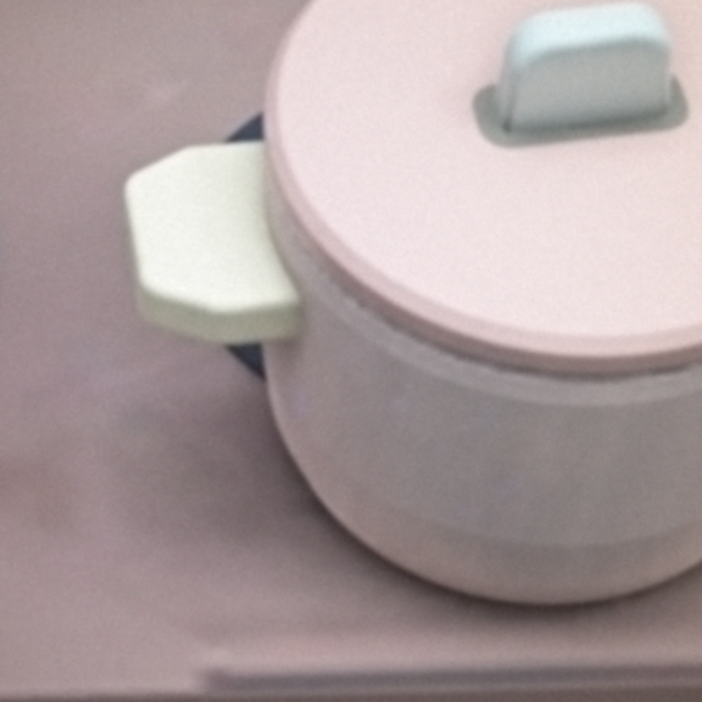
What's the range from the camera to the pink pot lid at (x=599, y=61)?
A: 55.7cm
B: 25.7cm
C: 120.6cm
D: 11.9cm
A
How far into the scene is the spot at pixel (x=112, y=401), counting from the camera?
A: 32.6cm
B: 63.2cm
B
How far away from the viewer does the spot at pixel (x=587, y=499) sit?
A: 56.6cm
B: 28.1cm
A
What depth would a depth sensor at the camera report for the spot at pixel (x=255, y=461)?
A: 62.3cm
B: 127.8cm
A
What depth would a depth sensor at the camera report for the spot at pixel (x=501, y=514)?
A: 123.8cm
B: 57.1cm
B
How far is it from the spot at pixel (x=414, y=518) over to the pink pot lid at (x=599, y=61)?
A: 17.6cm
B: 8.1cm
B
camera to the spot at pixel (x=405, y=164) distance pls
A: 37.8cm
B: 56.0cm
B
